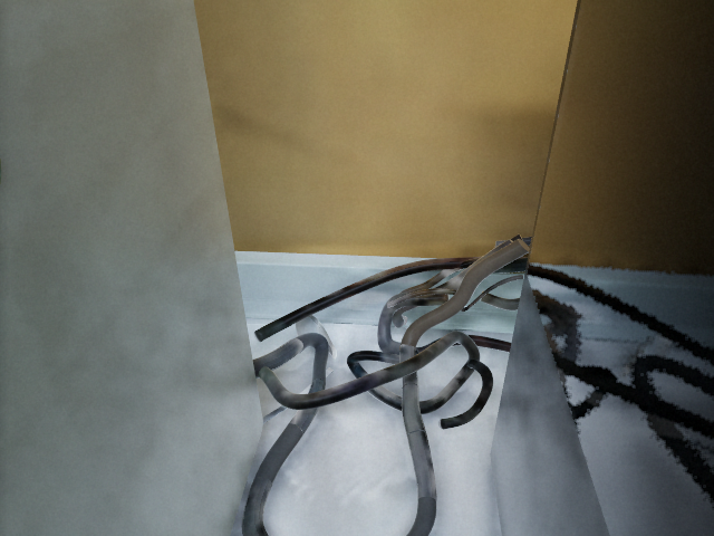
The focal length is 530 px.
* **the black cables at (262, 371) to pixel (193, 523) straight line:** 0.102 meters.
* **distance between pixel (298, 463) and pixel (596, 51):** 0.255 meters.
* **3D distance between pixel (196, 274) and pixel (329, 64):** 0.192 meters.
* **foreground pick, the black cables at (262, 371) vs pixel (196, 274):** Pixel (196, 274).
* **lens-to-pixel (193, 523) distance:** 0.206 meters.
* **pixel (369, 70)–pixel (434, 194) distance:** 0.096 meters.
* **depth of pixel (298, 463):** 0.307 meters.
